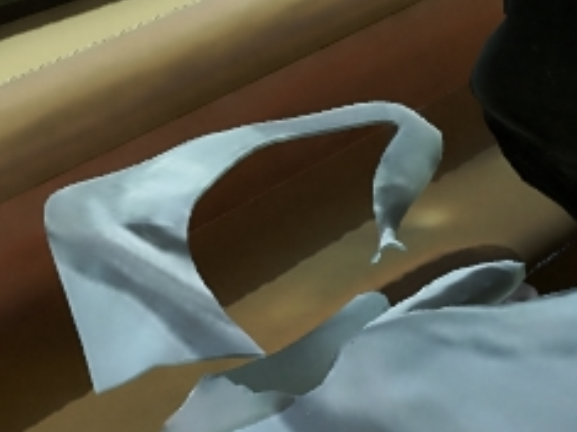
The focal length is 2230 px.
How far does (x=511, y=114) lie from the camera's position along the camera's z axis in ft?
1.704

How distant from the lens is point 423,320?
0.481 meters

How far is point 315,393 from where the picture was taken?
0.514 metres

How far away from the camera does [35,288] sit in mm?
664

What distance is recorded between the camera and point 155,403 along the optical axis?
0.593m

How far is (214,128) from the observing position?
0.722 metres

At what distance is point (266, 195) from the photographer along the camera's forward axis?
28.83 inches

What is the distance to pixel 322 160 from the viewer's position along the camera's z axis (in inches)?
29.92

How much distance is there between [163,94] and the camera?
0.648 m
